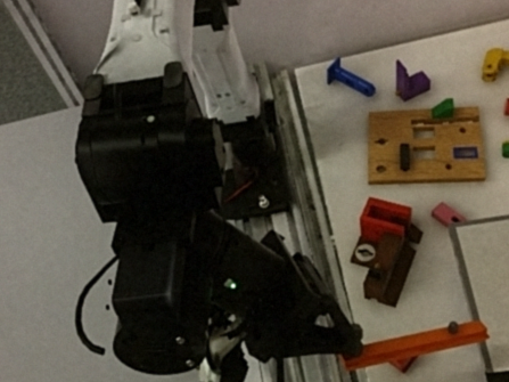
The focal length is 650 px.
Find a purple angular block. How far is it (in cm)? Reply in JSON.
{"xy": [405, 88], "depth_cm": 93.9}
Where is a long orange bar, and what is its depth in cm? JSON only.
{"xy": [444, 334], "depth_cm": 56.4}
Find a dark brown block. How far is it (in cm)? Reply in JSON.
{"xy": [386, 260], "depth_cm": 79.1}
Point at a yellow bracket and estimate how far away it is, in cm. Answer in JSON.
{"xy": [501, 57], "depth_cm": 94.7}
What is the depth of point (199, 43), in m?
0.63
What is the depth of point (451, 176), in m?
0.87
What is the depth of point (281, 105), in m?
1.02
